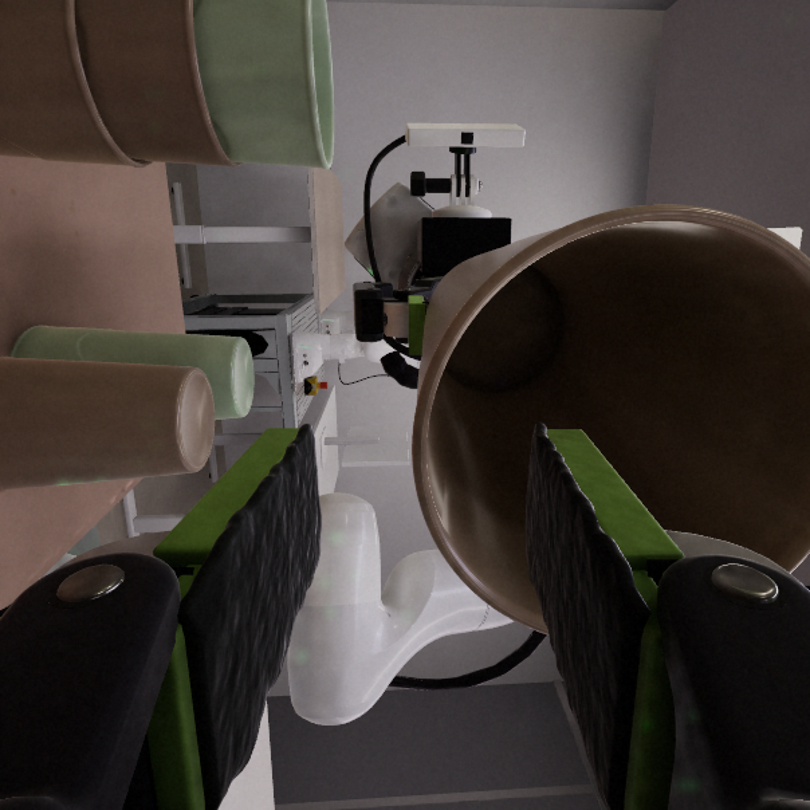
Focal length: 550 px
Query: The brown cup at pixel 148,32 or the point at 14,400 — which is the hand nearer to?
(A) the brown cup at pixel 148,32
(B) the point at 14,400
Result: A
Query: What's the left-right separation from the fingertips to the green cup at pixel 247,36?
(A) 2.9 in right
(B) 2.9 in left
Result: B
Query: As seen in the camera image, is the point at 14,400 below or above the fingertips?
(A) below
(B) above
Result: B
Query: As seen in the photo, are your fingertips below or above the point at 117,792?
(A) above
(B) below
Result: A
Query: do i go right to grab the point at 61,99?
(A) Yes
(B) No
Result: B
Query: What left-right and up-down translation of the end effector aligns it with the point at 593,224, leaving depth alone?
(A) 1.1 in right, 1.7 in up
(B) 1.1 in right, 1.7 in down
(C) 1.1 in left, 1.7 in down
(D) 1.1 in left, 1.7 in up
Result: A
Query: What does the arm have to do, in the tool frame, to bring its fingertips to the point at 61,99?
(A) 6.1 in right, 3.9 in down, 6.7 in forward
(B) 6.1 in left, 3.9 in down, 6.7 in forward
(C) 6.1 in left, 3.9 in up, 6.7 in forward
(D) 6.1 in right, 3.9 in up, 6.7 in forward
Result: C
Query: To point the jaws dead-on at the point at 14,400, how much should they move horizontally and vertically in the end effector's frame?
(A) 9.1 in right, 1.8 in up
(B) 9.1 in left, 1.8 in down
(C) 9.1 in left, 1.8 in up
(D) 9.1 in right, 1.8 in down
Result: B
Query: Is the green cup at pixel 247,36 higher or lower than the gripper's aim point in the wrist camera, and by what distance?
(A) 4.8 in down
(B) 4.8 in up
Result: B
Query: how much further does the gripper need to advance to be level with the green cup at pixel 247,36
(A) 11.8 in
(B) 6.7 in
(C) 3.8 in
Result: B
